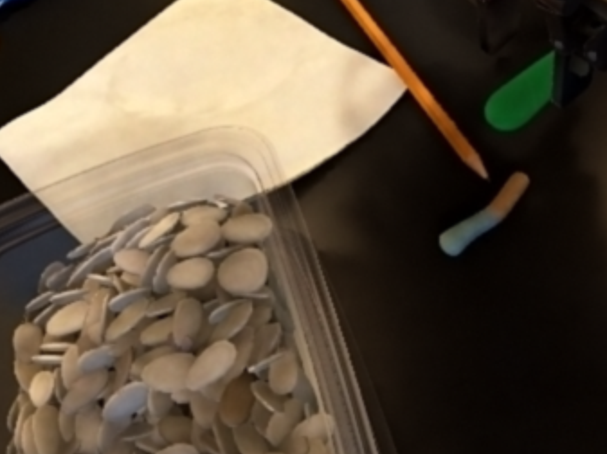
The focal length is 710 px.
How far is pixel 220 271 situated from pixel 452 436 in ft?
0.348

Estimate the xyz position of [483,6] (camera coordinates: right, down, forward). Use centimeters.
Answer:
(8.4, -10.3, 31.5)

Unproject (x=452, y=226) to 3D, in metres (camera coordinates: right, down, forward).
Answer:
(0.068, -0.001, 0.316)

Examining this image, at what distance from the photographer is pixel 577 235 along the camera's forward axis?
0.974 feet

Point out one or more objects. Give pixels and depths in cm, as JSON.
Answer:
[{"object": "green spoon", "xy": [516, 92], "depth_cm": 33.4}]

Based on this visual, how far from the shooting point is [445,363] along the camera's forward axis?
288mm

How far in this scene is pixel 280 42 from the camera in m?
0.399

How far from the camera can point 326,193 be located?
34.3cm

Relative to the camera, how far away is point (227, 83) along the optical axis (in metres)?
0.396

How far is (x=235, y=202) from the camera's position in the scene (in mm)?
295

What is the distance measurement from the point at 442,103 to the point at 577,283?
0.380 ft

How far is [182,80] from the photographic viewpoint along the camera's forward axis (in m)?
0.406

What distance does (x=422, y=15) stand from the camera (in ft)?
1.265
